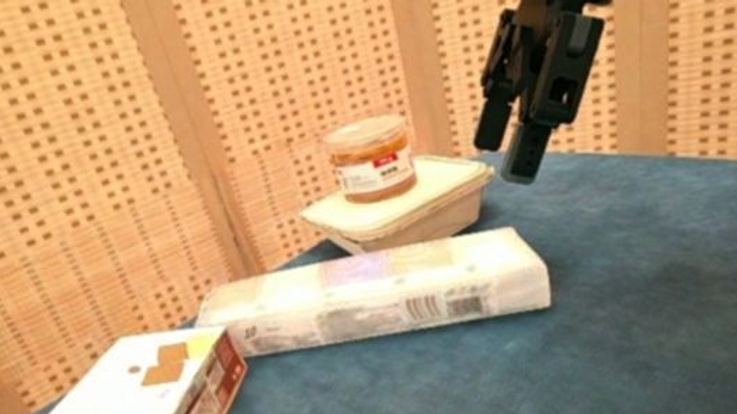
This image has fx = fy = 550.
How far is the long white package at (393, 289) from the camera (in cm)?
45.4
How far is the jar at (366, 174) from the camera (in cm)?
60.8
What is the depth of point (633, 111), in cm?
83.4
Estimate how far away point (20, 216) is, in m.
0.725
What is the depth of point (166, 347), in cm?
45.3
